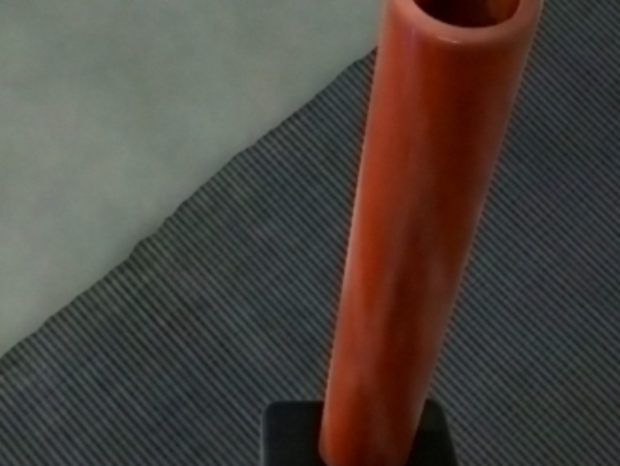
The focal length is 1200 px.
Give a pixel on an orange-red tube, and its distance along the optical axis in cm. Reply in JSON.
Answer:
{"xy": [469, 82], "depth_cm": 6.7}

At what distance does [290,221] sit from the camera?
46.1 cm

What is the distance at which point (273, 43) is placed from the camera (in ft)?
1.596

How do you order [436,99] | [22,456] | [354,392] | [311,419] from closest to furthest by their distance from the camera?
[436,99], [354,392], [311,419], [22,456]

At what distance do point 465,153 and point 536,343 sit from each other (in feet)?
1.298

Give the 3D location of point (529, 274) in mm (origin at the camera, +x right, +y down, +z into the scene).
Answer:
(84, 16, 466)

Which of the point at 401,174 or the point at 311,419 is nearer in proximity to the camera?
the point at 401,174

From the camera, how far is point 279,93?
1.574ft

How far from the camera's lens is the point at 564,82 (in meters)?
0.494

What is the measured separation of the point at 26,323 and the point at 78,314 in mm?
20

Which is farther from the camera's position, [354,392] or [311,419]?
[311,419]

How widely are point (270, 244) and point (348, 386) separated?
35.8 centimetres

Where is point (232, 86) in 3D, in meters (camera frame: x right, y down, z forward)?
(-0.031, -0.059, 0.478)

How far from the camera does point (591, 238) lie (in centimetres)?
47.4

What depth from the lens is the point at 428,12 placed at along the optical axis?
0.239 ft

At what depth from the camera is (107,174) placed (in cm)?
46.0

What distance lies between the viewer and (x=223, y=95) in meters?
0.476

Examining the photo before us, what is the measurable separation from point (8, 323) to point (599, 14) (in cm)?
27.1
